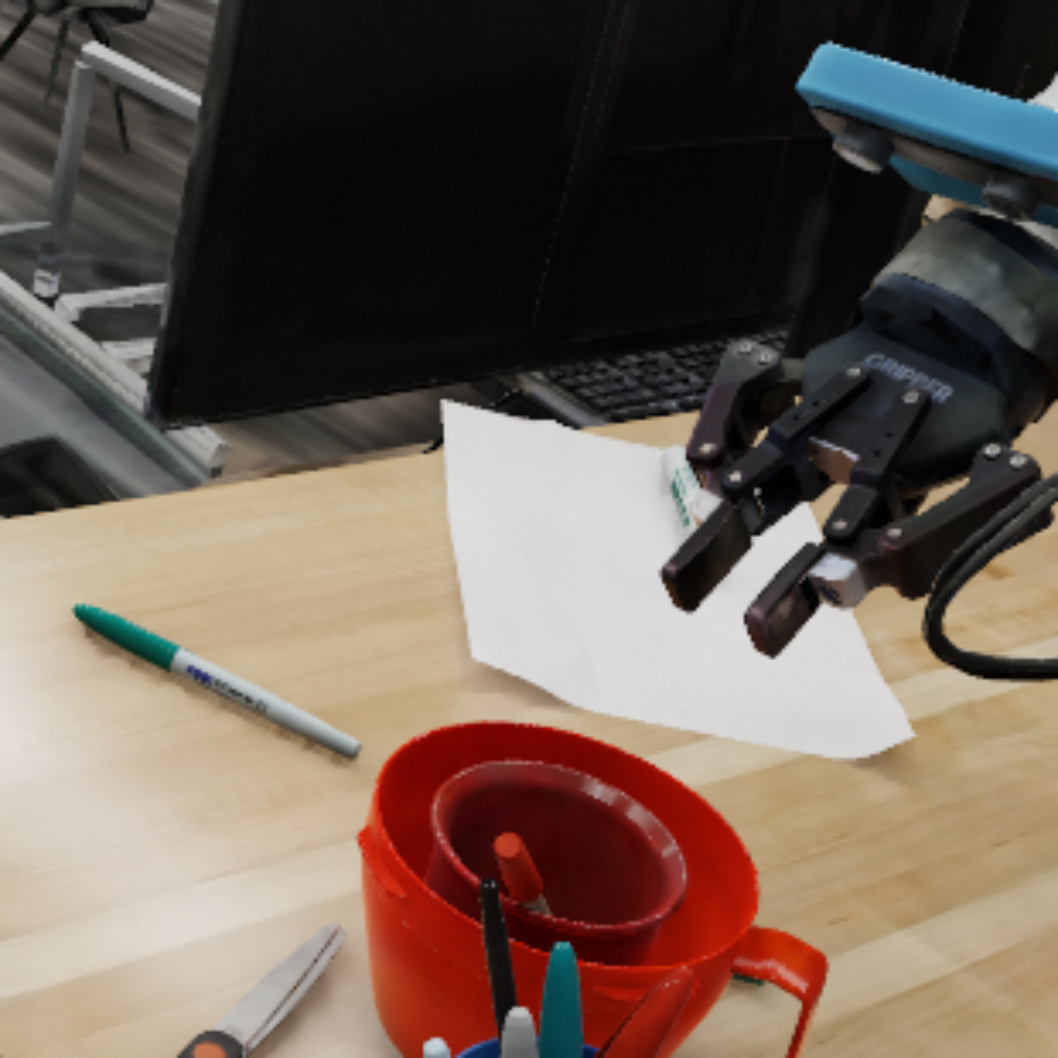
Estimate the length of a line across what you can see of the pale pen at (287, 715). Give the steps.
Physical size ≈ 8.9 cm
Opposite edges: (174, 659), (358, 751)
Size in the image = sqrt((358 - 174)^2 + (751 - 659)^2) = 206 px
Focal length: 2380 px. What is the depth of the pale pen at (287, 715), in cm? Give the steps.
Depth = focal length * physical size / size in the image = 2380 * 8.9 / 206 = 102.8 cm
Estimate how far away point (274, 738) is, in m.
0.986
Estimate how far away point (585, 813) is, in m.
0.849
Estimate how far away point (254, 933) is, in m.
0.866
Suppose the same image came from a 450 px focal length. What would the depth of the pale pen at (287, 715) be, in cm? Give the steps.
Depth = focal length * physical size / size in the image = 450 * 8.9 / 206 = 19.4 cm
